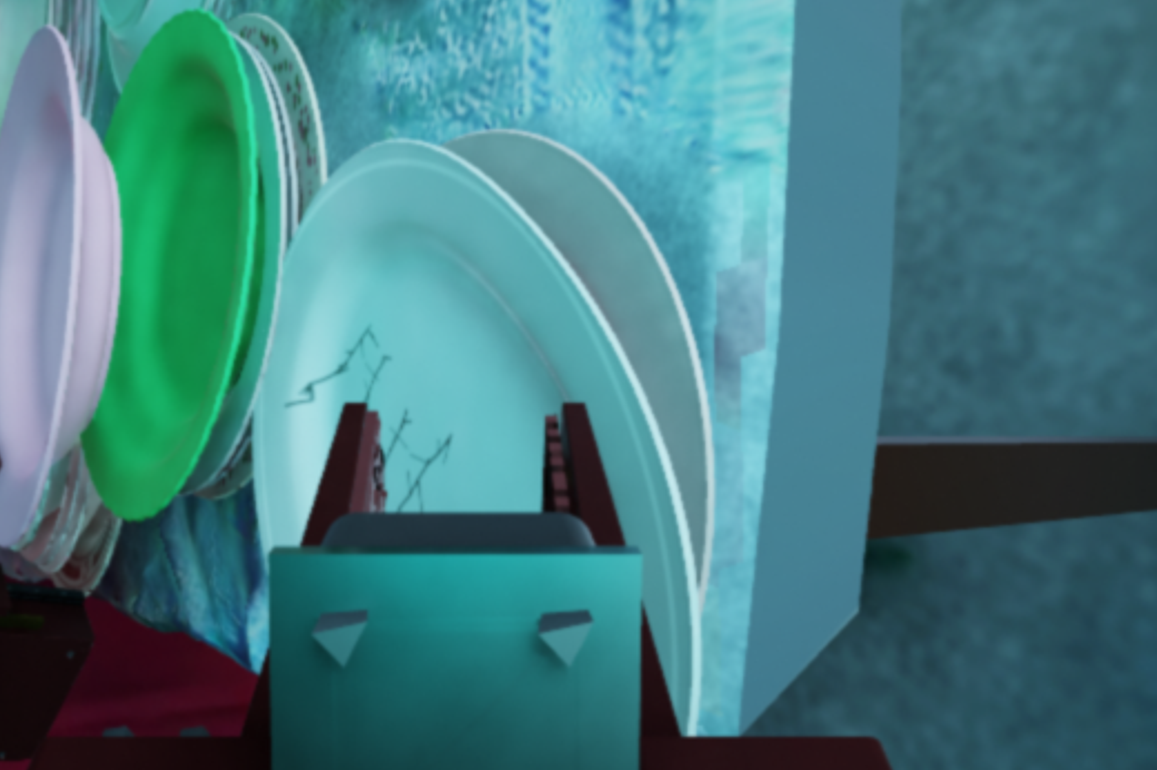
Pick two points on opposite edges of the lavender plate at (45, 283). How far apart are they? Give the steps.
Real span ≈ 18.7 cm
Edge pixels: (32, 520), (66, 42)
Span in pixels = √((66 − 32)² + (520 − 42)²) = 479 px
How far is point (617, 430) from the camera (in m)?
0.24
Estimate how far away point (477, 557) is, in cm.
7.3
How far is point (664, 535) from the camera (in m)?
0.22
